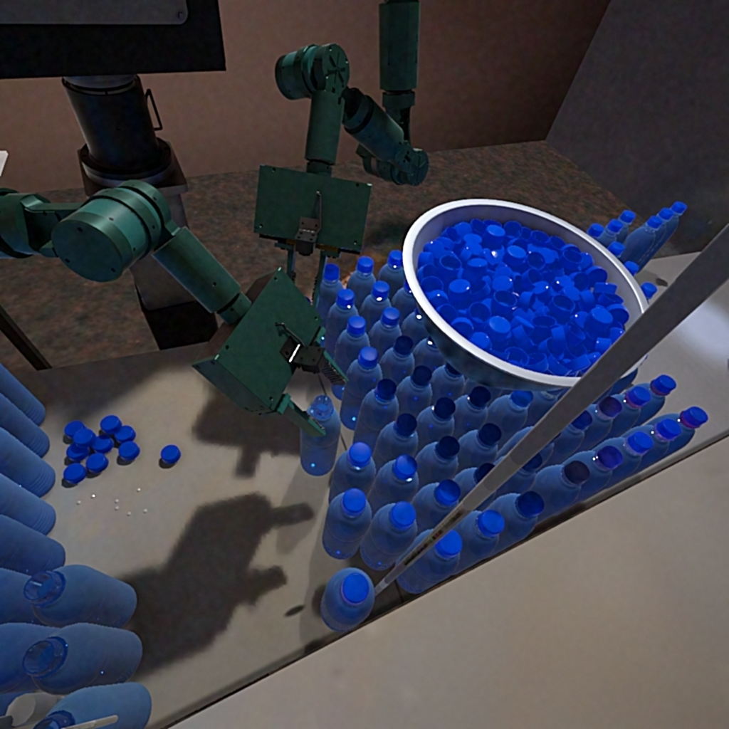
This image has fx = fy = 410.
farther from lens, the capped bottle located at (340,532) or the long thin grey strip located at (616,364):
capped bottle
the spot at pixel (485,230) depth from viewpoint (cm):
61.8
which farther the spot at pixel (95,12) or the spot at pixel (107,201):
spot at pixel (95,12)
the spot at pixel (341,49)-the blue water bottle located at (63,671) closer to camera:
blue water bottle located at (63,671)
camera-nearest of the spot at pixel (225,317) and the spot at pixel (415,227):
spot at pixel (225,317)
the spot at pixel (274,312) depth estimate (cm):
46.8
